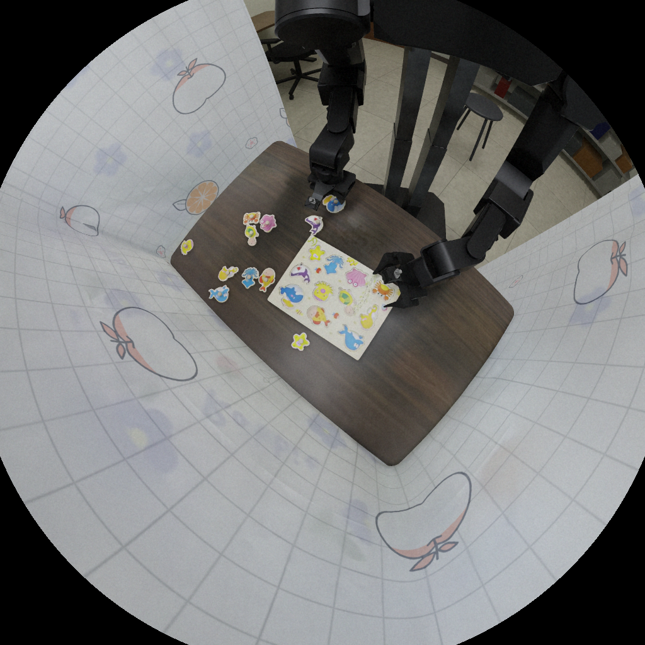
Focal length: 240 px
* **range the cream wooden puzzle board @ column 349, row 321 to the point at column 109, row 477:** 0.585 m
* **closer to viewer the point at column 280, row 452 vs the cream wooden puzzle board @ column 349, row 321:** the point at column 280, row 452
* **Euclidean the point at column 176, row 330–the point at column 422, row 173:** 0.770 m
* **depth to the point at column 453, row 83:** 0.246 m
